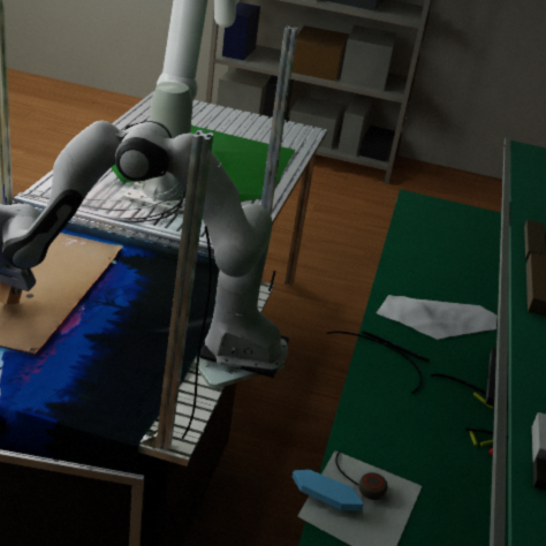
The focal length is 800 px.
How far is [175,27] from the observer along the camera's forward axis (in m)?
2.566

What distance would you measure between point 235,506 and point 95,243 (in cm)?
99.4

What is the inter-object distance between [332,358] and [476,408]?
1.357m

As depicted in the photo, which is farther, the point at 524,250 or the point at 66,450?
the point at 524,250

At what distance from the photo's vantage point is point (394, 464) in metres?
1.904

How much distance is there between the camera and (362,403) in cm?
207.2

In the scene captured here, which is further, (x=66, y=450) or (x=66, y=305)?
(x=66, y=305)

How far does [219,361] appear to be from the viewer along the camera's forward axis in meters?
2.092

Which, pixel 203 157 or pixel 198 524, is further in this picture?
pixel 198 524

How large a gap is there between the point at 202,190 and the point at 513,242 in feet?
3.809

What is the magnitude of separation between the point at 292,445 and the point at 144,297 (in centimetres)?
95.6

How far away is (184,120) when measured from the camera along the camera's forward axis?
2578 mm

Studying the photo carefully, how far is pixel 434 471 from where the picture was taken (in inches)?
74.86

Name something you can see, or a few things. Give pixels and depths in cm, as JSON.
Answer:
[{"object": "crumpled white-grey sheet", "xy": [467, 320], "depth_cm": 244.0}, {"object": "brown rectangular block", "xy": [545, 300], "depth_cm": 196.0}]

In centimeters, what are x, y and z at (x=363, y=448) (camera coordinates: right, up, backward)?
(21.8, -42.4, -193.6)

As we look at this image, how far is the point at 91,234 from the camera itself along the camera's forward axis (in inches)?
102.51

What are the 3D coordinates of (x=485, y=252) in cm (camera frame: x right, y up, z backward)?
(75.6, 7.2, -283.4)

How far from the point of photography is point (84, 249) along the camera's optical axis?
2512mm
